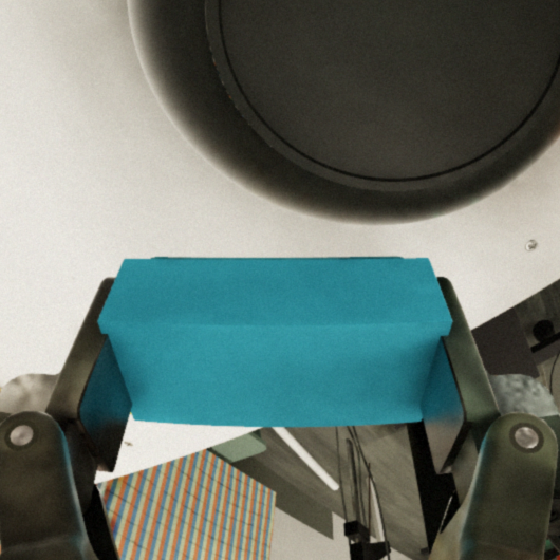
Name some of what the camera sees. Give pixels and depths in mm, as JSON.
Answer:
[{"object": "blue building block toy", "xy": [212, 317], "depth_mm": 86}]

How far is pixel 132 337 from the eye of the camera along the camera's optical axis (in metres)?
0.09

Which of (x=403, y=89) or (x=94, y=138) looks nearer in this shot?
(x=403, y=89)

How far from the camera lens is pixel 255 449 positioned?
1509 mm

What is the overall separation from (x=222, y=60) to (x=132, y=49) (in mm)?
83

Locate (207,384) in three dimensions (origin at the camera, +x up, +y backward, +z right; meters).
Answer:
(-0.021, -0.095, -0.014)

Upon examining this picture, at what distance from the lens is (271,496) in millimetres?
1626

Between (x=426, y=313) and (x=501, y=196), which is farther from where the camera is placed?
(x=501, y=196)

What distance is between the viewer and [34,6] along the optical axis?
15.4 cm

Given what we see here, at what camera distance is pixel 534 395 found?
77 mm

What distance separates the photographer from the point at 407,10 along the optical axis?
0.322 feet

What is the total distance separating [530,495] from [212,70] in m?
0.11

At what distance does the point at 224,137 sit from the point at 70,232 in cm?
13.3

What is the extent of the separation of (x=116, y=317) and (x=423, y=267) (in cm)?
6.0

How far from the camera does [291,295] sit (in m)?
0.09

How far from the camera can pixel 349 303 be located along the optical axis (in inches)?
3.47

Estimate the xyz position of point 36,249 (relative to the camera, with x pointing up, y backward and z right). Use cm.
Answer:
(1.2, -23.0, -12.5)

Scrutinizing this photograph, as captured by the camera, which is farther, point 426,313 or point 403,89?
point 403,89
